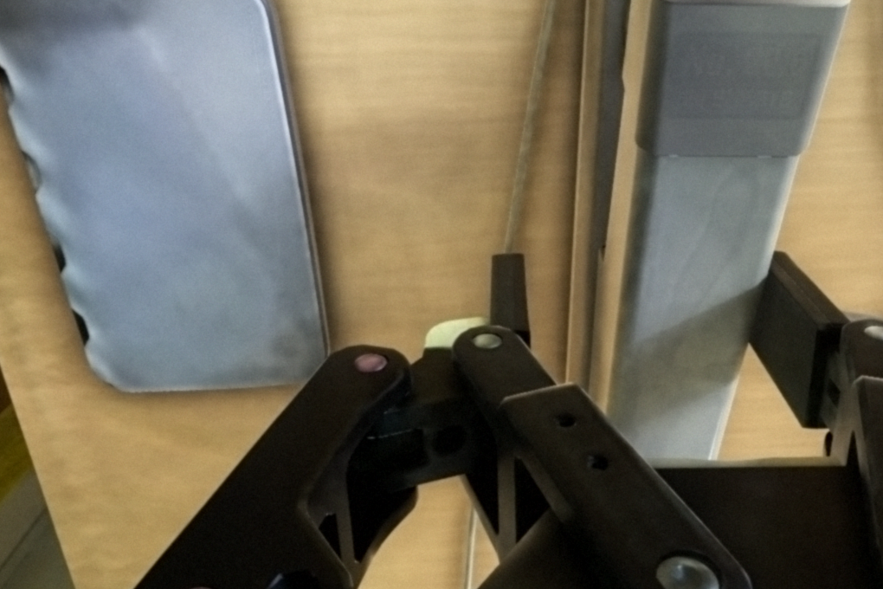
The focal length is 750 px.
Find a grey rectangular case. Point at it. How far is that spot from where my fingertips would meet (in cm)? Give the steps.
Where the fingertips would meet: pixel (632, 286), depth ≈ 17.3 cm
Grey rectangular case: pixel (100, 115), depth ≈ 17.6 cm
Ahead = object depth − fingertip depth = 17.6 − 17.3 = 0.3 cm
Right of the fingertips ≈ -12.5 cm
Down from the fingertips ≈ -4.0 cm
Total distance = √(ahead² + right² + down²) = √(0.3² + (-12.5)² + (-4.0)²) = 13.1 cm
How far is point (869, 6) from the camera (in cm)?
18.2
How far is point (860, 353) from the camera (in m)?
0.117
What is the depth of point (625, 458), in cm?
8.8
